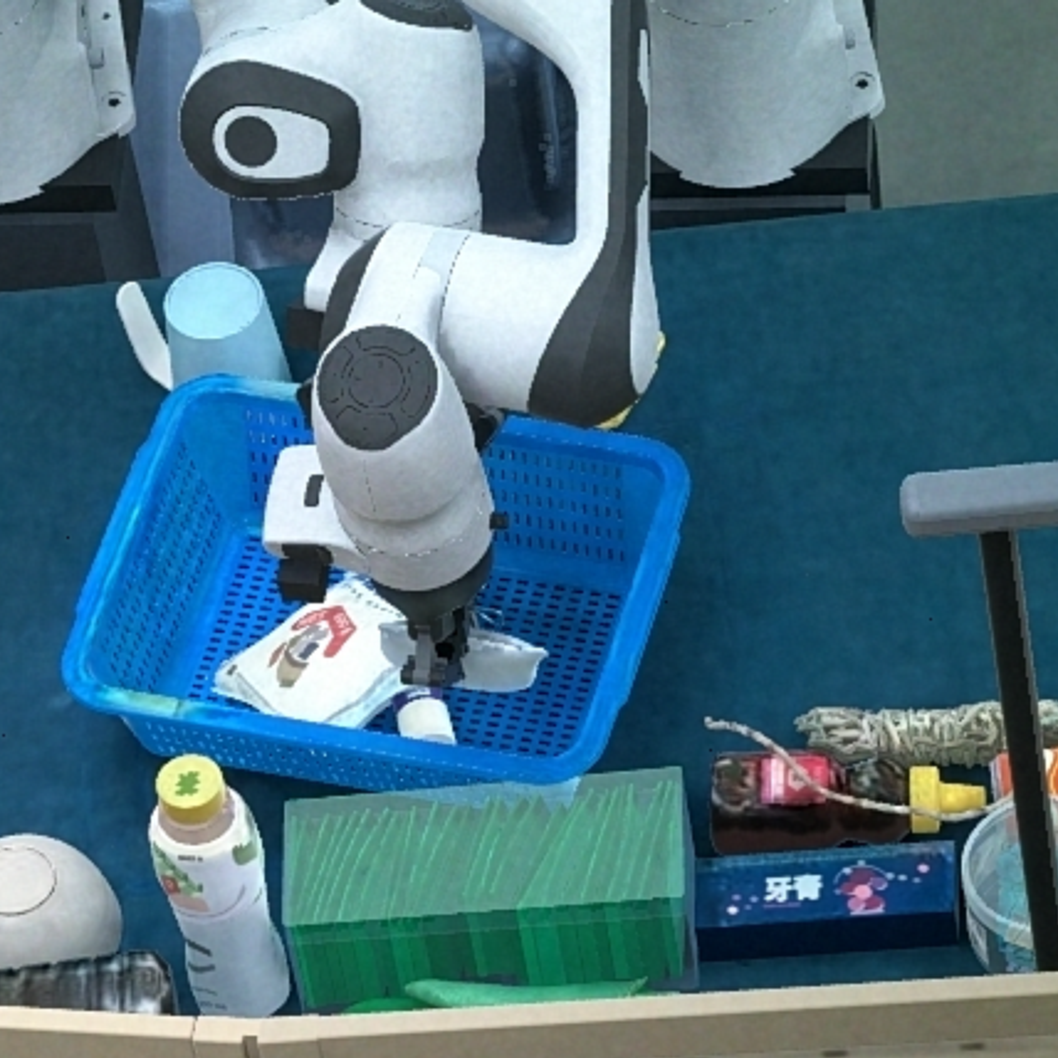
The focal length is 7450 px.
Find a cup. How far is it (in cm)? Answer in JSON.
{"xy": [238, 320], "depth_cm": 473.3}
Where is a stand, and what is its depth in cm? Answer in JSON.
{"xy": [1002, 507], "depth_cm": 361.5}
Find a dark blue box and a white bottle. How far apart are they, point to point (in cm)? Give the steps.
Dark blue box: pixel (772, 908), depth ≈ 447.5 cm
White bottle: pixel (226, 905), depth ≈ 441.4 cm
Offset across the image ≈ 32.8 cm
Depth offset = 447.5 - 441.4 = 6.1 cm
Distance = √(offset across the image² + depth offset²) = √(32.8² + 6.1²) = 33.4 cm
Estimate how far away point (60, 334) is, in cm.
488.0
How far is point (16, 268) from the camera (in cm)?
498.3
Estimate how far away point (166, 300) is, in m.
4.75
